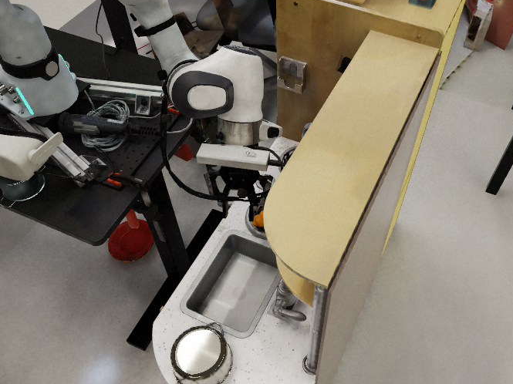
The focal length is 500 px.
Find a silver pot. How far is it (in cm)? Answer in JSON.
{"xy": [208, 349], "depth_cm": 102.4}
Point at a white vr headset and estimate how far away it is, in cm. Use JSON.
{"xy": [25, 158], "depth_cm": 104.6}
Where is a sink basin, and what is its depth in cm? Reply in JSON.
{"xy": [232, 283], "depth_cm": 126.0}
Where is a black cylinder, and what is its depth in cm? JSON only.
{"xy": [89, 123], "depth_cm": 121.1}
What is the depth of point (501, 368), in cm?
165.2
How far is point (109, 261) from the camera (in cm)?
186.7
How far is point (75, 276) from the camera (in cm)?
182.6
